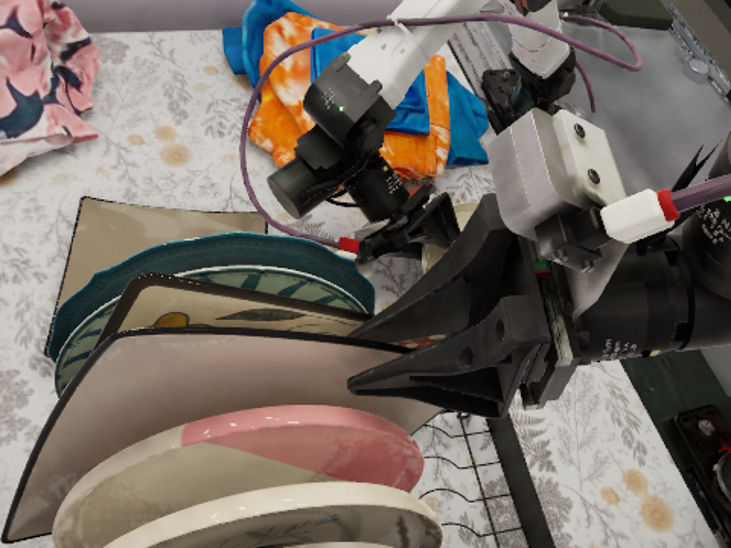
The photo places the black dish rack near (521, 475) at a depth of 74.7 centimeters.
The point at (542, 267) is at a depth of 30.9 centimeters.
Measured from the camera, the point at (256, 145) is 102.1 centimeters away.
The camera sees the point at (579, 57) at a depth of 129.2 centimeters.
